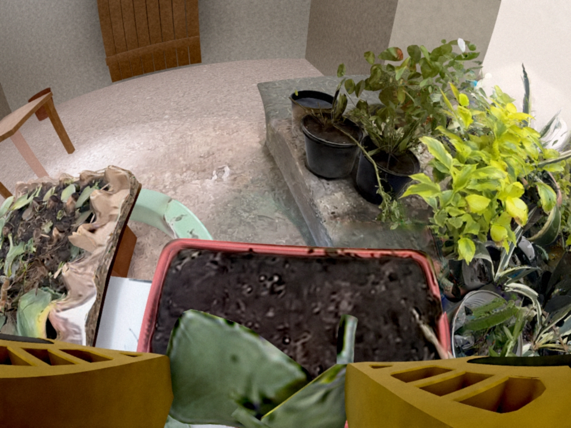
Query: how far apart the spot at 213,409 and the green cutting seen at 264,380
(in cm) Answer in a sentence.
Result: The spot at 213,409 and the green cutting seen at 264,380 sit about 2.1 cm from each other.
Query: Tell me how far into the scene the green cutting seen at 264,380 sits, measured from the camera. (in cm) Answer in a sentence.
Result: The z-distance from the camera to the green cutting seen at 264,380 is 6.3 cm.
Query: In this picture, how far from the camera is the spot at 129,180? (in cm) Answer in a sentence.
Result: In camera coordinates, the spot at 129,180 has a depth of 27.2 cm.
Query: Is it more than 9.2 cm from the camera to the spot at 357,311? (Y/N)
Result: Y.
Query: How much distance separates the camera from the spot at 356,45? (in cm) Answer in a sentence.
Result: Measured from the camera, the spot at 356,45 is 146.9 cm away.
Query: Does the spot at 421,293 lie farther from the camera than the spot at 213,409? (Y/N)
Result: Y.
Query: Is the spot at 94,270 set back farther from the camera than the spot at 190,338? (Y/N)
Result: Y.
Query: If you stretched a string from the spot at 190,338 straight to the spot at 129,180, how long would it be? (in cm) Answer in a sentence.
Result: distance from the spot at 190,338 to the spot at 129,180 is roughly 27.9 cm
